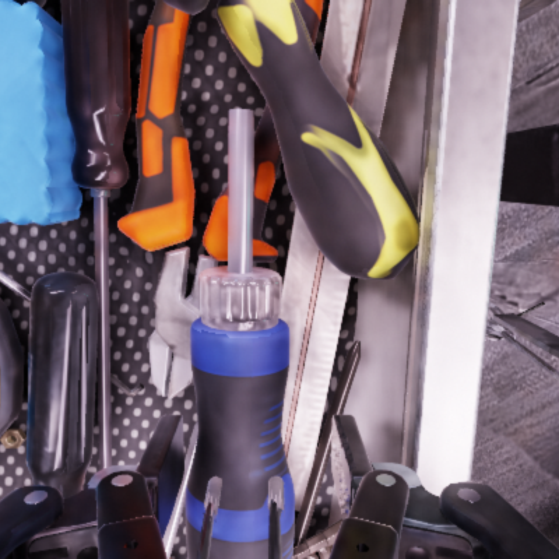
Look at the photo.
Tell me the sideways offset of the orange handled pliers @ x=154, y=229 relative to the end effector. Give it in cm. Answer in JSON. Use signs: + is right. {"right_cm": -3}
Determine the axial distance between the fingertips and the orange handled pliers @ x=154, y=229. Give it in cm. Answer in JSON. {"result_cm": 1}
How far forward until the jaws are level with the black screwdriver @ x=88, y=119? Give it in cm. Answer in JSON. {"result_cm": 1}
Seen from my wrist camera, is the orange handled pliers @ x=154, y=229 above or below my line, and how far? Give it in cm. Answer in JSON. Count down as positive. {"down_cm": -7}
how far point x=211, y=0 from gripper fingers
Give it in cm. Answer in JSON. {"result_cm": 15}
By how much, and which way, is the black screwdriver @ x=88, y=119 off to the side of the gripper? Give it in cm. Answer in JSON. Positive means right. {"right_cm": -5}
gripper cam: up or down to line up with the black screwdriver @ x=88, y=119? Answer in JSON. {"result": "up"}
